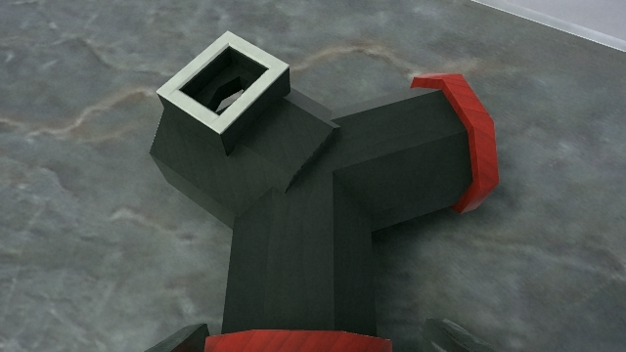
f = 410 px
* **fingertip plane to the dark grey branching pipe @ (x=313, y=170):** 2cm
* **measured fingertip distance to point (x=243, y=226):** 3cm
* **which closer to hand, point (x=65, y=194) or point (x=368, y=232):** point (x=368, y=232)
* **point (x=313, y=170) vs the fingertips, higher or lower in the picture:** higher
